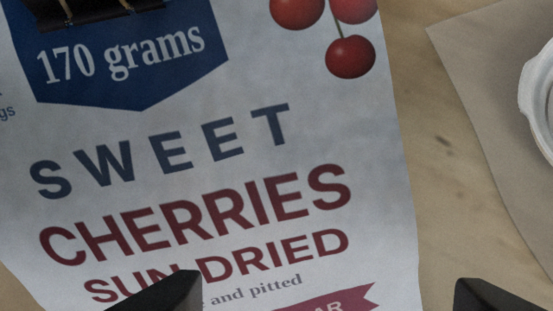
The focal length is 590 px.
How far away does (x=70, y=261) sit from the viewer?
0.18 m

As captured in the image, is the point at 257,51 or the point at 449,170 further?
the point at 449,170

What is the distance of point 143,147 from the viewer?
0.15 m

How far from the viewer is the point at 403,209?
0.17 metres

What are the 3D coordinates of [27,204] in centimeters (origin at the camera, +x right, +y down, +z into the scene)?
(-7.0, 1.4, 16.6)

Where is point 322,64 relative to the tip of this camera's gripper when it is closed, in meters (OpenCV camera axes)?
(0.002, -0.050, 0.035)

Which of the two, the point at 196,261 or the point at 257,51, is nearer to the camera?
the point at 257,51

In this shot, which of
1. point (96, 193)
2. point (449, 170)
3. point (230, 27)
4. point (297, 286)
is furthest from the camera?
point (449, 170)

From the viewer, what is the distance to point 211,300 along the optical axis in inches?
7.46

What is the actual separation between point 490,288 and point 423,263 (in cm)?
16.3

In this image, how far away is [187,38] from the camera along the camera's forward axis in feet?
0.46

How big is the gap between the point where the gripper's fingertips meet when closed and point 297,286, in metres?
0.08

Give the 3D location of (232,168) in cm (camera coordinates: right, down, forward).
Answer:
(-1.2, 0.4, 15.9)

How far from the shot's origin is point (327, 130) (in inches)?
6.13

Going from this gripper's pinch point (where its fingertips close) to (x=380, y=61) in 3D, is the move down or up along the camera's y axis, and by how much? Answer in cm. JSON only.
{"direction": "up", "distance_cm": 5.0}

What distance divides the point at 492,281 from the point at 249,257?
0.12 m

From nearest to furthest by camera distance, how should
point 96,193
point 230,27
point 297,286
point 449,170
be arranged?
point 230,27
point 96,193
point 297,286
point 449,170

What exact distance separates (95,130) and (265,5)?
5.4 cm

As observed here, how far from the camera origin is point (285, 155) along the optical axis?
159mm

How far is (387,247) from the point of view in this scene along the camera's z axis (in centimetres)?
18.0

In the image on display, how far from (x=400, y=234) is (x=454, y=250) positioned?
0.09 metres

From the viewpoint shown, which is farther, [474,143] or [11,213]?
[474,143]

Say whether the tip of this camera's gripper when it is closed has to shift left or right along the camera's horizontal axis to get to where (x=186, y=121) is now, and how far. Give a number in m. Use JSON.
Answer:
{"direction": "left", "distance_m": 0.032}

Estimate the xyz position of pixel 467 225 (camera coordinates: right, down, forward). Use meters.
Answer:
(0.084, 0.031, 0.261)

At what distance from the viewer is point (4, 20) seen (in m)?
0.14

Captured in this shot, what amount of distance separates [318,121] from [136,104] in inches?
1.83

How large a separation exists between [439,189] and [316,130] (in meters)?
0.13
